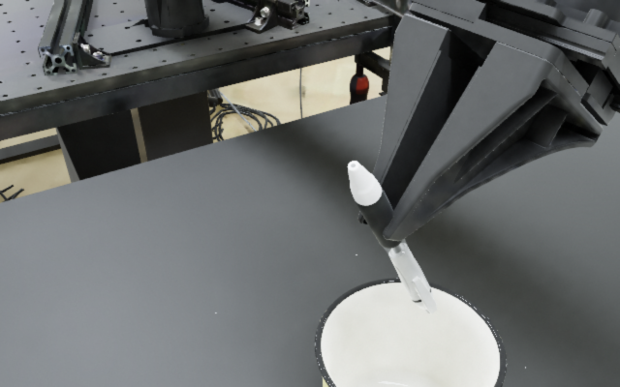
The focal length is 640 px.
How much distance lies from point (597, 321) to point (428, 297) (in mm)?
225

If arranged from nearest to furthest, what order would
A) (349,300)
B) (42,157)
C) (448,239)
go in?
(349,300)
(448,239)
(42,157)

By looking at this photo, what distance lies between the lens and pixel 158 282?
0.484m

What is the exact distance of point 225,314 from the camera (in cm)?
45.8

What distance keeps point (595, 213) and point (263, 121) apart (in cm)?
162.0

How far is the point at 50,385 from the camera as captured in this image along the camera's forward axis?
1.351 ft

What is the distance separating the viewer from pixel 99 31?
68.7 cm

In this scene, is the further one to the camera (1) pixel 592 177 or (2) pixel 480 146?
(1) pixel 592 177

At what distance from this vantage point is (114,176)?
59.5cm

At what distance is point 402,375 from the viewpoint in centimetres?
40.0

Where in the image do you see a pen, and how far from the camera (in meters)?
(398, 253), 0.256 meters

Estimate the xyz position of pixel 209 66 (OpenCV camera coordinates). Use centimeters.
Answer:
(-10.3, -13.1, 65.7)

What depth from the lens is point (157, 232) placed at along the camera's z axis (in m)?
0.531

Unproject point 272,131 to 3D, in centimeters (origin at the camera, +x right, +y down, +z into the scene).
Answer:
(-3.8, -6.4, 65.7)

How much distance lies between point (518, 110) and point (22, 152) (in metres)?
1.927

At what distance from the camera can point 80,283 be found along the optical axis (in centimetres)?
48.4

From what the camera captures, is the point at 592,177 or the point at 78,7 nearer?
the point at 592,177

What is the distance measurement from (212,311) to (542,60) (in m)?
0.319
